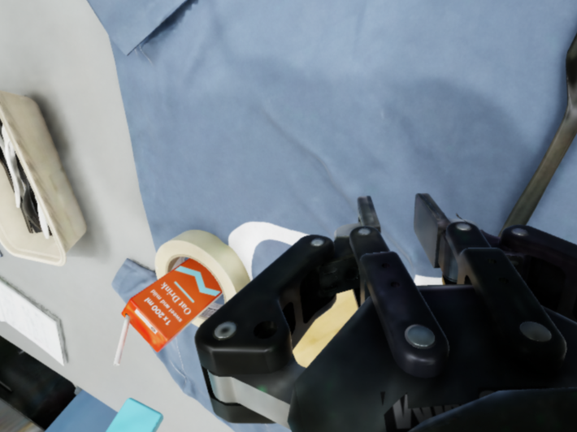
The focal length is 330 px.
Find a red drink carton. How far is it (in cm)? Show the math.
Position in the image: (147, 313)
Edge pixels: (155, 281), (192, 322)
Size in pixels = √((192 - 155)² + (322 - 281)²) = 55 px
Physical size ≈ 5.2 cm
Distance from the camera = focal length × physical size / size in pixels = 330 × 5.2 / 55 = 31.2 cm
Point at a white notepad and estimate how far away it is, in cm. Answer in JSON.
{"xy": [7, 295], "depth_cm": 64.3}
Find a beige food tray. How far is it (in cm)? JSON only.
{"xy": [58, 202], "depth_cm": 39.7}
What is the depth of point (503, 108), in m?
0.19
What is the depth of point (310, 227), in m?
0.29
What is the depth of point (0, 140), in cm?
42.0
